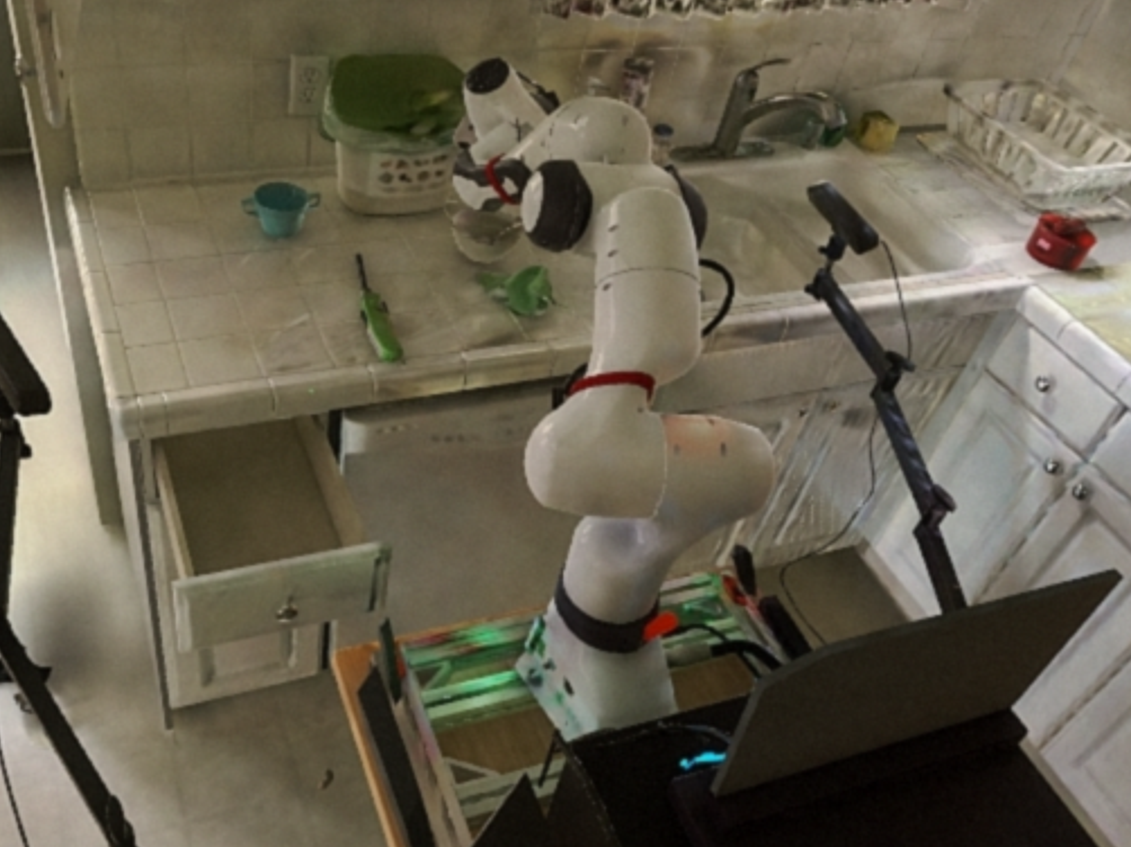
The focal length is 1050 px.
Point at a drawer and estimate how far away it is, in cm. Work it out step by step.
Location: (278, 512)
Edges: (171, 545), (357, 517)
Size in pixels = √((357 − 171)² + (545 − 517)²) = 188 px
Real size ≈ 26.7 cm
Distance from the camera = focal length × real size / size in pixels = 1050 × 26.7 / 188 = 149.1 cm
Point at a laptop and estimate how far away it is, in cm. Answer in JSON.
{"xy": [841, 832], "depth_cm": 95.8}
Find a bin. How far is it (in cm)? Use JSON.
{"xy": [417, 113], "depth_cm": 183.8}
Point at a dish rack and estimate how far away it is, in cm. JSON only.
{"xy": [1082, 188], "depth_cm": 228.9}
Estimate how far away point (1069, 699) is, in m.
2.176
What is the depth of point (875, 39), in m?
2.325
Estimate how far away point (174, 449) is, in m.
1.721
